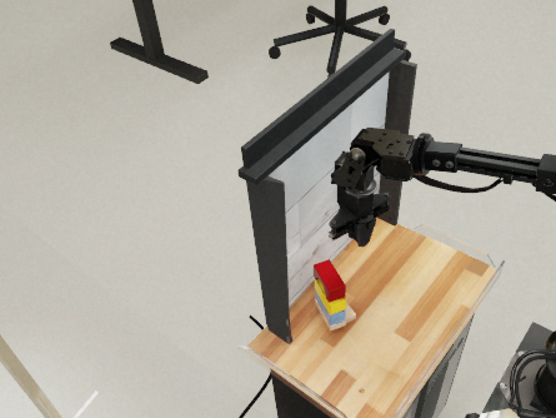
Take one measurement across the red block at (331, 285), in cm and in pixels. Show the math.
True size: about 6.6 cm
Opposite edges: (319, 262), (339, 298)
Size in the image = sqrt((339 - 319)^2 + (298 - 262)^2) = 41 px
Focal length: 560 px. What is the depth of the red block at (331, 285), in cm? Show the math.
Distance = focal length * true size / size in the image = 560 * 6.6 / 41 = 90.1 cm
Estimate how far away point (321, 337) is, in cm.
93.7
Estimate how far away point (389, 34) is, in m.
0.835
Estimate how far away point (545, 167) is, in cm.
55.5
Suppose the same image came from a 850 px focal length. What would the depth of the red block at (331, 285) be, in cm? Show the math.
Distance = focal length * true size / size in the image = 850 * 6.6 / 41 = 136.8 cm
